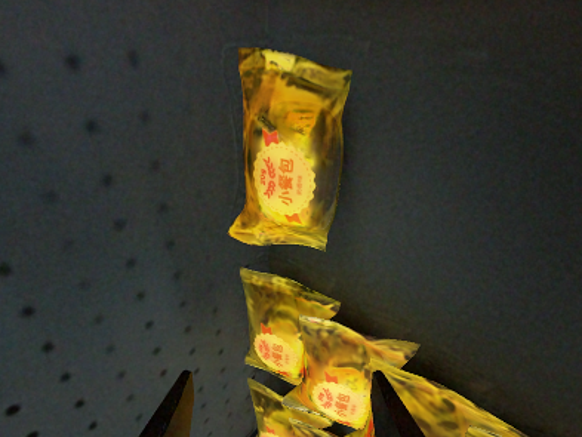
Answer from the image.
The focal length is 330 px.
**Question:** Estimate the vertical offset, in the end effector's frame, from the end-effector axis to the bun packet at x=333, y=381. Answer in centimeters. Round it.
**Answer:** down: 8 cm

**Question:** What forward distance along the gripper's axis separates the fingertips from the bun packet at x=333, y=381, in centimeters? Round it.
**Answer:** 9 cm

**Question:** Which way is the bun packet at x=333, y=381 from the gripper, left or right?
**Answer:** right

